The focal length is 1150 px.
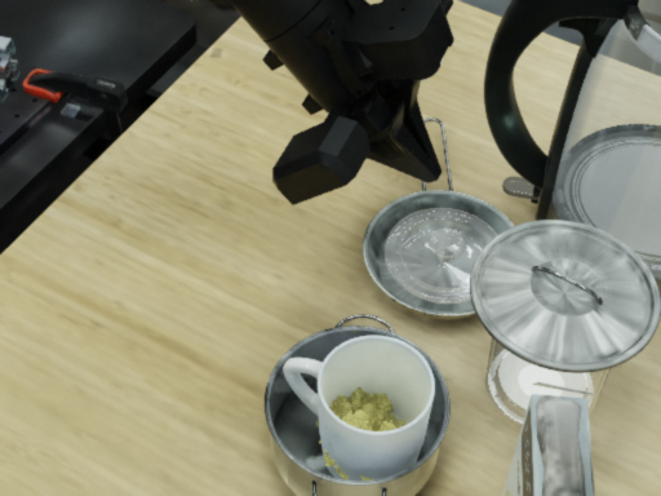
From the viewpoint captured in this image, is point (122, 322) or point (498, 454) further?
point (122, 322)

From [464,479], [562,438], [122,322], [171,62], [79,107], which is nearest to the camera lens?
[562,438]

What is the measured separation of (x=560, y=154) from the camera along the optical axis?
2.793ft

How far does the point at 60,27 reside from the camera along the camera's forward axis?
3.811 ft

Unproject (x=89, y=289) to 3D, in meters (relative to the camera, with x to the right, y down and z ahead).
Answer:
(-0.180, 0.031, 0.859)

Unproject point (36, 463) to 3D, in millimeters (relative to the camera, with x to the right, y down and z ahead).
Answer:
(-196, 144, 766)

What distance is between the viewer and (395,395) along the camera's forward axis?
2.531 ft

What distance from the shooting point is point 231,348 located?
828mm

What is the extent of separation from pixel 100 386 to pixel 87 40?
1.537 feet

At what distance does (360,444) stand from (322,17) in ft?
0.884

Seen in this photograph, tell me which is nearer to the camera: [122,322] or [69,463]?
[69,463]

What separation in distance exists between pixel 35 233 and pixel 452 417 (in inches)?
13.94

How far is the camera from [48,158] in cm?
104.8

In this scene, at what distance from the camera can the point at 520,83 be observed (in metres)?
1.014

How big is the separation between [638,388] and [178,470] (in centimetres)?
32.7

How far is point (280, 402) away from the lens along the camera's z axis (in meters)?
0.782

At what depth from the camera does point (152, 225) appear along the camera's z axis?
901 millimetres
